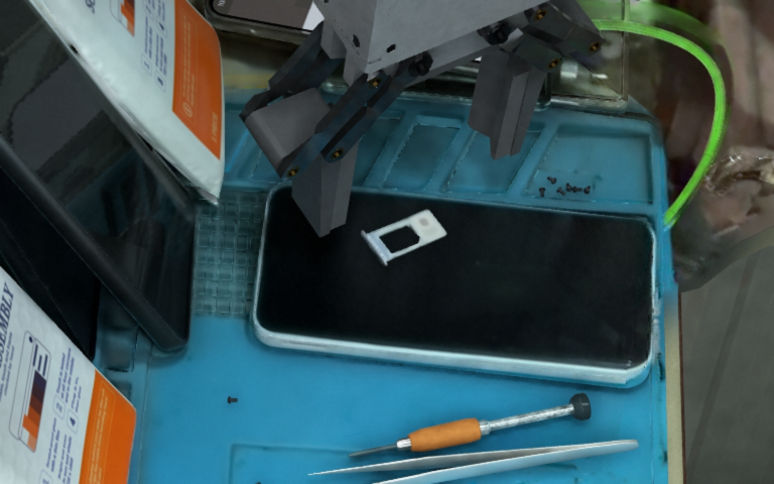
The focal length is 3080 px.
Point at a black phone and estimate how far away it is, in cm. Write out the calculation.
Position in the image: (487, 304)
Endpoints: (258, 261), (654, 305)
Span in the image = √((654 - 258)² + (305 - 261)²) = 398 px
True span ≈ 16.2 cm
Depth = focal length · true span / span in the image = 3080 · 16.2 / 398 = 125.4 cm
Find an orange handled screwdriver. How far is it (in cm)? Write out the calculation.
Position in the image: (472, 434)
Endpoints: (351, 452), (590, 405)
Span in the image = √((590 - 351)² + (452 - 405)²) = 244 px
True span ≈ 9.7 cm
Depth = focal length · true span / span in the image = 3080 · 9.7 / 244 = 122.4 cm
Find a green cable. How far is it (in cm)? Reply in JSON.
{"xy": [704, 59], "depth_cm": 132.5}
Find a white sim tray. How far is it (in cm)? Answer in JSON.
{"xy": [423, 230], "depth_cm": 126.2}
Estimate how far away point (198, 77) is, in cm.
126.8
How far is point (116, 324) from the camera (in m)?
1.236
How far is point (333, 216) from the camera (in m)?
1.216
